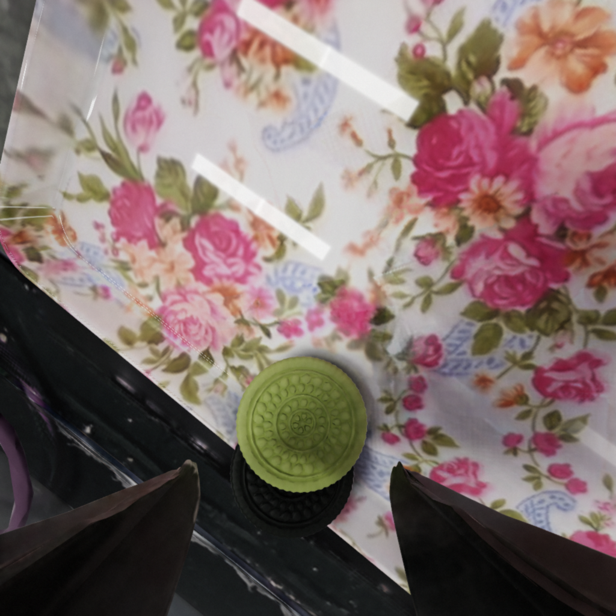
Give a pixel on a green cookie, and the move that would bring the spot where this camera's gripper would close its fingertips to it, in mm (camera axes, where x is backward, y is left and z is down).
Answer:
(322, 429), offset (-31, -8, 6)

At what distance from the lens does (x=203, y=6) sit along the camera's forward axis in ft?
0.357

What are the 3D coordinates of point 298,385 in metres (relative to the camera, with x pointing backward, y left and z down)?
(-0.120, 0.003, 0.027)

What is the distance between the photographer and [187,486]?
8.2cm

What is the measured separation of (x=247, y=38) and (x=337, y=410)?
12.5 centimetres

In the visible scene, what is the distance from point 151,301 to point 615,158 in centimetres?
16.4

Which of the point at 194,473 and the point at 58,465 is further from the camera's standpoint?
the point at 58,465

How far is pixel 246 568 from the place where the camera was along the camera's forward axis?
0.177 metres

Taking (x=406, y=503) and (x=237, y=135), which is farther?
(x=237, y=135)

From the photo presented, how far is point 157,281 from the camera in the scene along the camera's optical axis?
0.143 m

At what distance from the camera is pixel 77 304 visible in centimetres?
14.1

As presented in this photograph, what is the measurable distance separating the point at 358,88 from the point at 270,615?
245mm

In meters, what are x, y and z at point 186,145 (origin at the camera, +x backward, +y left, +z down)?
(-0.123, 0.044, -0.059)

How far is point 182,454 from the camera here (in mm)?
169

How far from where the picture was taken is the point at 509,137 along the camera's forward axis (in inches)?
3.77

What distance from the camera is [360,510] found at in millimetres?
138

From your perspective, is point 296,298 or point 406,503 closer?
point 406,503

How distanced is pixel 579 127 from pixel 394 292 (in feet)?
0.215
